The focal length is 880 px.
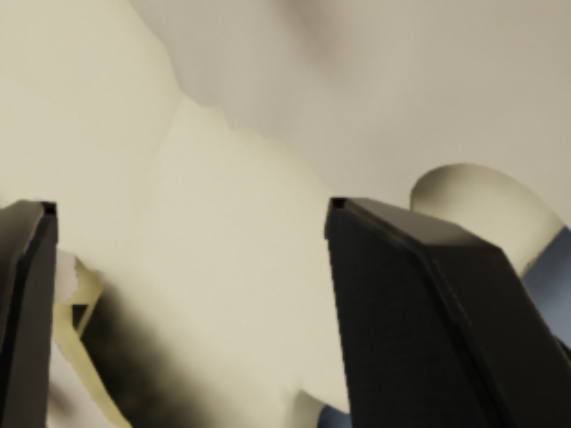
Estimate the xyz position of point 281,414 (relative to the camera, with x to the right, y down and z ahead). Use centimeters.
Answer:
(-0.1, 5.6, 24.3)

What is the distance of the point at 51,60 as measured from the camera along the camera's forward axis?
215 millimetres

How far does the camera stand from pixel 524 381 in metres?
0.065

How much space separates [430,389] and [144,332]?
20.2 cm

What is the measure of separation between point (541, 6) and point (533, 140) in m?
0.022

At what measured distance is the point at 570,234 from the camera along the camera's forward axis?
199 mm

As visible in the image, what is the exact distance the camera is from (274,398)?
0.241 meters

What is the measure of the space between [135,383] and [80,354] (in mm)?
45

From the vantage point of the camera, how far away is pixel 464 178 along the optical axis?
180mm

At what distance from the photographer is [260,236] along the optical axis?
0.211 metres

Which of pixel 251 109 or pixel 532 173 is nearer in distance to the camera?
pixel 532 173

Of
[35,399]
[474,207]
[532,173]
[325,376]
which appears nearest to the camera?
[35,399]

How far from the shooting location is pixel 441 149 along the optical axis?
0.169m

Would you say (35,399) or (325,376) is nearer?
(35,399)

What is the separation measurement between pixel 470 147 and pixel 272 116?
0.043m

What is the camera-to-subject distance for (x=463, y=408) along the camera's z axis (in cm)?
6.7

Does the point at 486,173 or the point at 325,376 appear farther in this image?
the point at 325,376

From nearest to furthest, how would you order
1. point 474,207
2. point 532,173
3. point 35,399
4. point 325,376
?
point 35,399, point 532,173, point 474,207, point 325,376

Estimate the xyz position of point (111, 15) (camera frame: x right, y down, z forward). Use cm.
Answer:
(-4.0, -4.6, 20.4)

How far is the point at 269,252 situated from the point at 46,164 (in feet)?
0.233

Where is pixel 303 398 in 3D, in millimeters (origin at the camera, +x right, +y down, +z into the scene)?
(5, 51, 245)

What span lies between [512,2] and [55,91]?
0.385 ft

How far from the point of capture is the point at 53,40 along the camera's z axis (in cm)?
21.2
